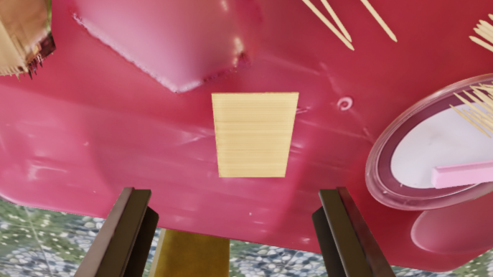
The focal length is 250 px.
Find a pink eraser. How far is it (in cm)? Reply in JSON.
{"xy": [489, 171], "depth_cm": 22.8}
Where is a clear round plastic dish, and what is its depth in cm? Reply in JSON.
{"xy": [423, 149], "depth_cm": 22.5}
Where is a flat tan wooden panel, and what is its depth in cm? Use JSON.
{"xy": [242, 144], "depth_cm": 22.2}
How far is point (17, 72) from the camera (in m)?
0.14
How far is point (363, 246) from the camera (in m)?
0.09
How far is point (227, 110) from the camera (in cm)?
20.0
